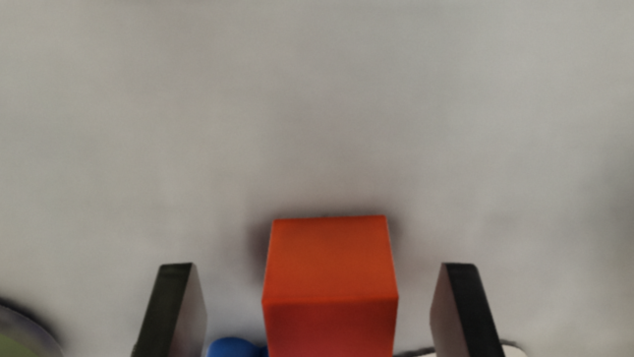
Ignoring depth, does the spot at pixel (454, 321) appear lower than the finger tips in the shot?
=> yes
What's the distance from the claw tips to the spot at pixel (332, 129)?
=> 1.3 inches
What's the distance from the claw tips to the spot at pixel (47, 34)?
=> 2.9 inches
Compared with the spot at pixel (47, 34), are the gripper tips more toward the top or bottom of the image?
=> bottom
